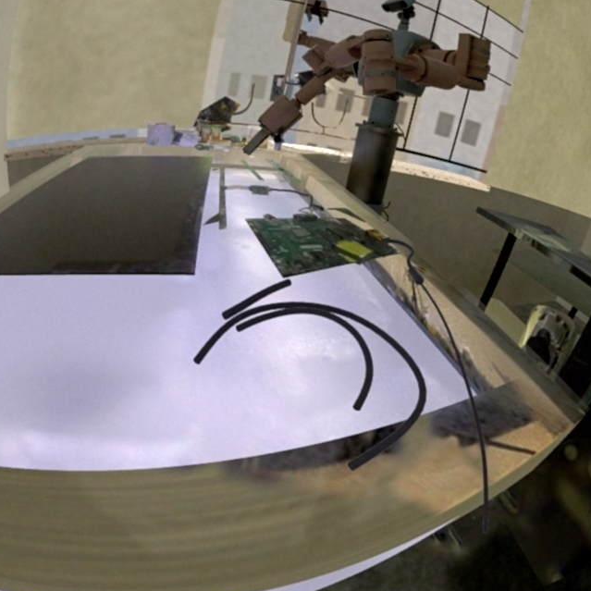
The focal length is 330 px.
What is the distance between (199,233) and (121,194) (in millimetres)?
246

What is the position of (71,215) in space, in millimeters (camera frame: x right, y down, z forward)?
(-365, -122, 440)

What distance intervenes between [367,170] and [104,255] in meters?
0.985

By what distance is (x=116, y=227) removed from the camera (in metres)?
0.420

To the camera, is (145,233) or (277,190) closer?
(145,233)

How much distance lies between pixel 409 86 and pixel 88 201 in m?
0.994

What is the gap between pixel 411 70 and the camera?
0.585m

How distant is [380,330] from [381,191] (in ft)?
3.261

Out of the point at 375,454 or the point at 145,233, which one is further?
the point at 145,233

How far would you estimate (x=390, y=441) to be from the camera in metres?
0.194

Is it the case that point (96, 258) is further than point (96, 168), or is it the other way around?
point (96, 168)

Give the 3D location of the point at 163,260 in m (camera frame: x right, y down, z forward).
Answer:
(-0.154, -0.039, 0.361)

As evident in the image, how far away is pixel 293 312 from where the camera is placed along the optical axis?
0.308m

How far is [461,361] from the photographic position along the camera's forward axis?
27.3 cm

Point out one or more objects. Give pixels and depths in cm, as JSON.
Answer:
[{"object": "green circuit board", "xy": [337, 248], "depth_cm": 41.4}, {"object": "black lcd panel", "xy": [133, 223], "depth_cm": 43.9}]

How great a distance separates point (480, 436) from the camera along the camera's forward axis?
7.91 inches

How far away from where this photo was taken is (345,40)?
0.591m

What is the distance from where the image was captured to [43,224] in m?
0.405
